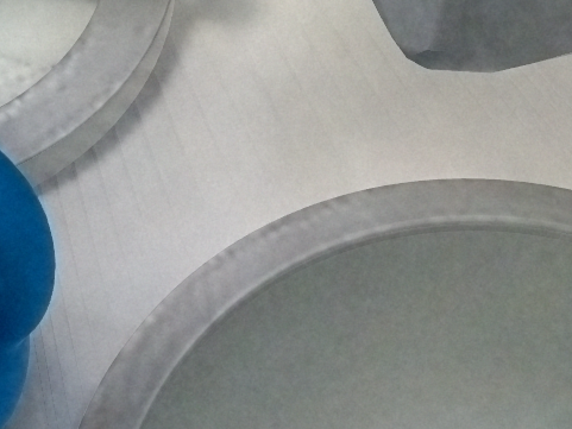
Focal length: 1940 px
Measured from the camera, point [364, 74] is thirty-nine centimetres away.
Point [372, 338] sits thirty-eight centimetres from the camera.
Point [495, 290] appears at a camera distance of thirty-eight centimetres.
Seen from the camera, point [488, 94] lies at a depth of thirty-nine centimetres.
The estimated depth of point [463, 315] from the camera is thirty-nine centimetres.
Taking depth into account, point [463, 315] and point [488, 94] are four centimetres apart.
The camera depth at point [138, 252] is thirty-six centimetres.
